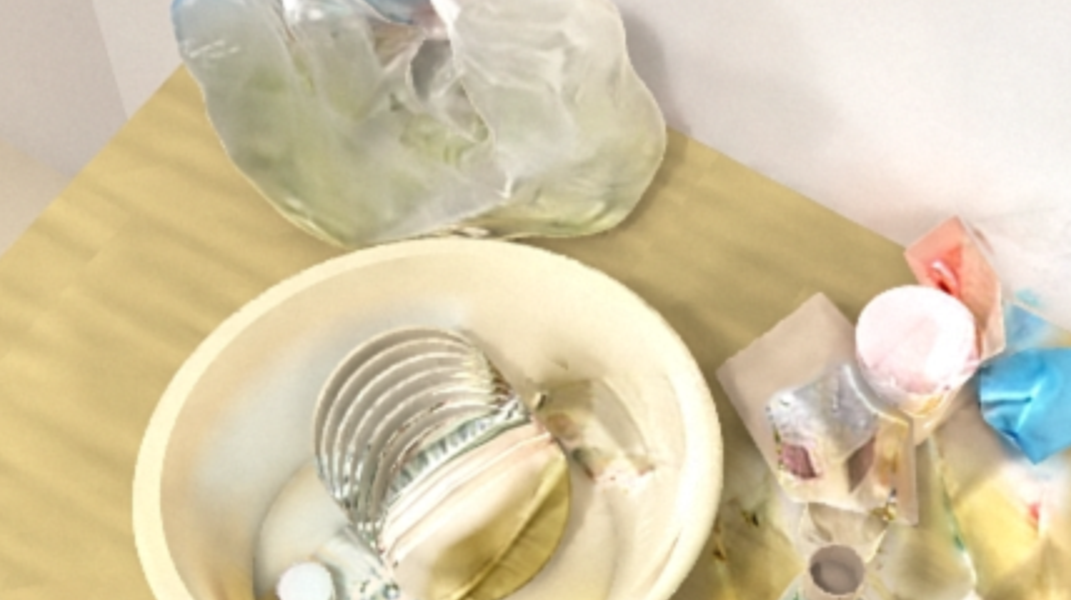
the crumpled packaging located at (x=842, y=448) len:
0.16 m.
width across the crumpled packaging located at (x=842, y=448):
0.09 m.
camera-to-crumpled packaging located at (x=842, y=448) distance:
1.20 m.
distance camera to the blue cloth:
1.24 m.
